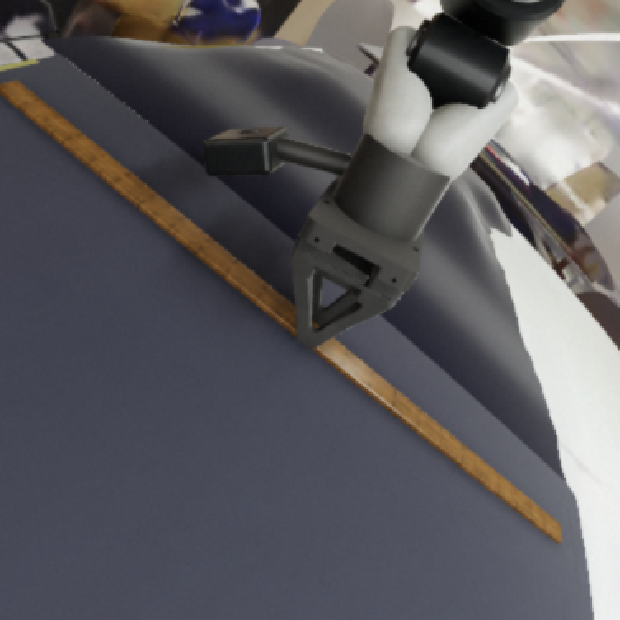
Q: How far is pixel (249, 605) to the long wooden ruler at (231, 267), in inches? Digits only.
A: 8.5
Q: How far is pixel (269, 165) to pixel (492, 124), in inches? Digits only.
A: 5.0
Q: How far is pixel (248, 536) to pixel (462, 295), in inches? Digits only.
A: 21.5
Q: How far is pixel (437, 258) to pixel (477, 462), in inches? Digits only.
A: 16.6
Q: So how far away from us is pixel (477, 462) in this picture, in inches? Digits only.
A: 14.6
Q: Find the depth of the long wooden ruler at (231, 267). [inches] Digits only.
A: 12.9
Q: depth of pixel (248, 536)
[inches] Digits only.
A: 8.3
